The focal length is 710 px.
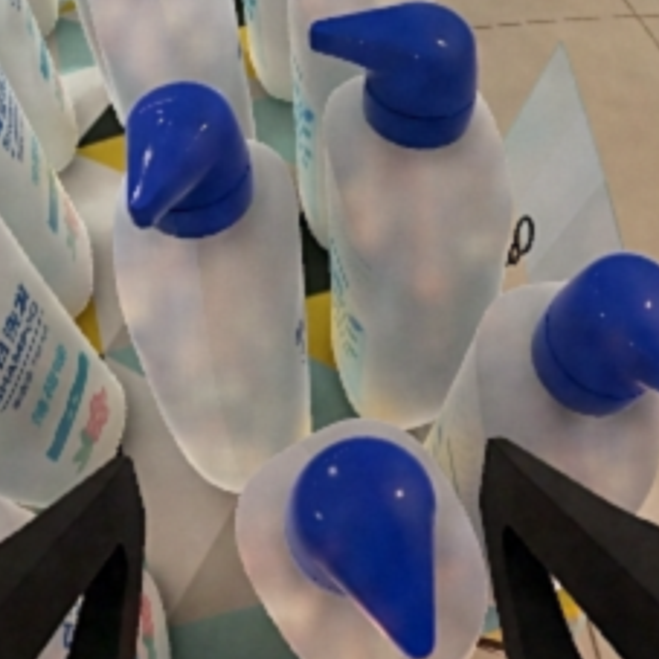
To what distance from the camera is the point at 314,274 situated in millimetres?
436

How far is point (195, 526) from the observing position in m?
0.37

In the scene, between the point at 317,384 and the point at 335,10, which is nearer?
the point at 335,10

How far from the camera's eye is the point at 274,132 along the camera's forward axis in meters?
0.48

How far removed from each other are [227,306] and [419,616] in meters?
0.12

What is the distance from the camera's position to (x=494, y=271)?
0.25 m

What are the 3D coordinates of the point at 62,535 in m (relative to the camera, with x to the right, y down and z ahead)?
(-0.031, 0.024, 0.077)

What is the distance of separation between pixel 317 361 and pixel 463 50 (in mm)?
244

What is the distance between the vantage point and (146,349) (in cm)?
22.8

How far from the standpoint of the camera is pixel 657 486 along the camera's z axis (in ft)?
3.03

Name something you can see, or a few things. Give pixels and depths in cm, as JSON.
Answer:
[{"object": "white pump bottle", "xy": [184, 140], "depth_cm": 17.7}]

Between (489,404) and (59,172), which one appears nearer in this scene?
(489,404)

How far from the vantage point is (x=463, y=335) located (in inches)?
10.66

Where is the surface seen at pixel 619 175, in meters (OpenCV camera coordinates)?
(0.497, -0.272, 1.146)

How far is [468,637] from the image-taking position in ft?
0.63

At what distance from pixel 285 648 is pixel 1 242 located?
0.808 ft

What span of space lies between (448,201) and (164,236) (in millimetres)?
92

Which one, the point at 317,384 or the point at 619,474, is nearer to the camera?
the point at 619,474
